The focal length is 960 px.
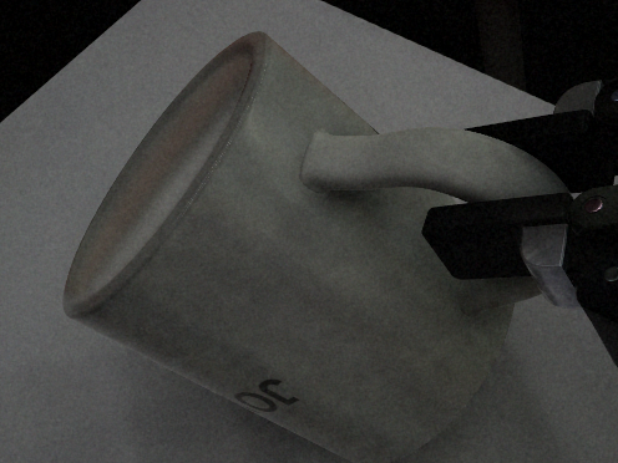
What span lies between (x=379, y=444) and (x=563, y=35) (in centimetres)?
114.9

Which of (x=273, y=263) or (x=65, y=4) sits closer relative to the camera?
(x=273, y=263)

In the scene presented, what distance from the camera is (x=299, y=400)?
0.269 m

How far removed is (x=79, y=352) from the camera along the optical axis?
37.1cm

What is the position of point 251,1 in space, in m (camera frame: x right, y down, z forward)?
(-0.029, -0.114, 0.478)

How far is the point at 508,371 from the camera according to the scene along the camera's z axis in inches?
13.37

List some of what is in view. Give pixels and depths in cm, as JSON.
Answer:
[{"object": "white cup", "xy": [262, 266], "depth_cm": 24.3}]

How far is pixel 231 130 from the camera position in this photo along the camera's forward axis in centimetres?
23.8

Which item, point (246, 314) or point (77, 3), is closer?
point (246, 314)

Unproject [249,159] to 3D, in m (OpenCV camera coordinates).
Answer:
(-0.015, -0.018, 0.238)

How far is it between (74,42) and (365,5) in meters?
0.444

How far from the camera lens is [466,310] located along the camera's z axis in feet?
0.888

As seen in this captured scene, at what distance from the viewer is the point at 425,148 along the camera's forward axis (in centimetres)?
23.1

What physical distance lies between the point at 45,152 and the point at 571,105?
27.5 cm

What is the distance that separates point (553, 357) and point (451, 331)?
8.7 centimetres

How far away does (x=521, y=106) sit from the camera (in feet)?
1.351

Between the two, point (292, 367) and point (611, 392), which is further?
point (611, 392)

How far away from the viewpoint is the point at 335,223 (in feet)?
0.820
